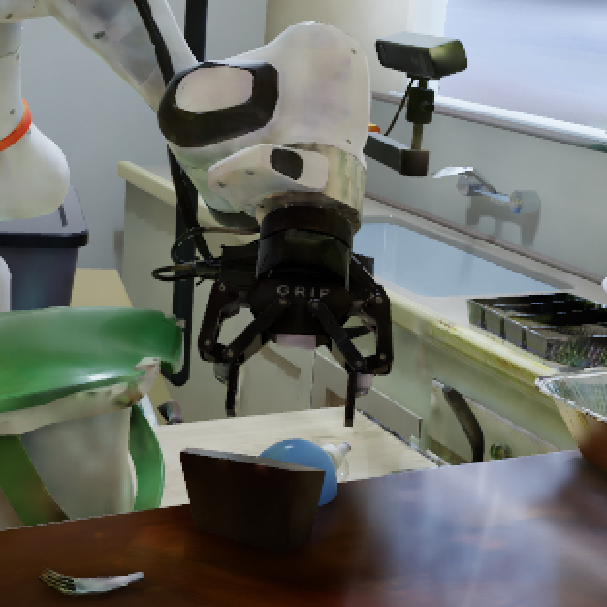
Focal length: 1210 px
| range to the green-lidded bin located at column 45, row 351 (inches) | 37 |
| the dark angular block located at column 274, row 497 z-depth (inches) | 32 |
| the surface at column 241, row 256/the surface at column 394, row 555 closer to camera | surface at column 394, row 555 |
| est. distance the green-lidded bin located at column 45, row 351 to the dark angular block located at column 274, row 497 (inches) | 10 |
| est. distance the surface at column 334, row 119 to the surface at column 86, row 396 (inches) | 12 |
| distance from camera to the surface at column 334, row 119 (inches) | 39 |
